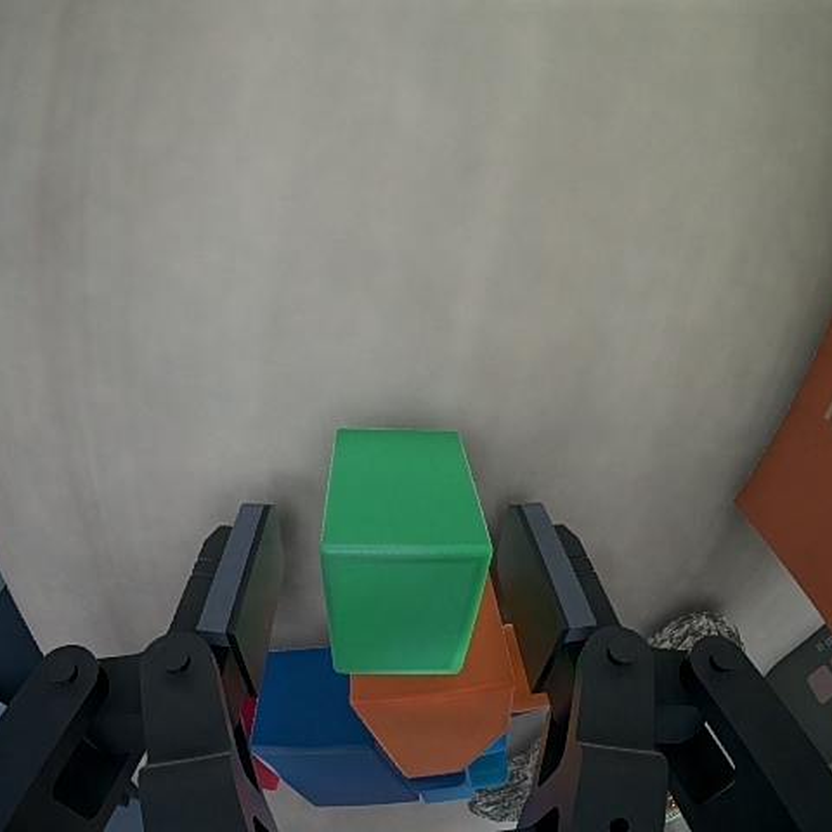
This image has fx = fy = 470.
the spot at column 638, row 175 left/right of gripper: Right.
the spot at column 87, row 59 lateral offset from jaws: Left: 6.4 centimetres.
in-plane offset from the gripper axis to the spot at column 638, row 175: Right: 5.1 centimetres, up: 8.1 centimetres.
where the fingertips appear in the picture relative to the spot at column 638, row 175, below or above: Below.
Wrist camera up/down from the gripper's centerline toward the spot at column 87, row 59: Up.
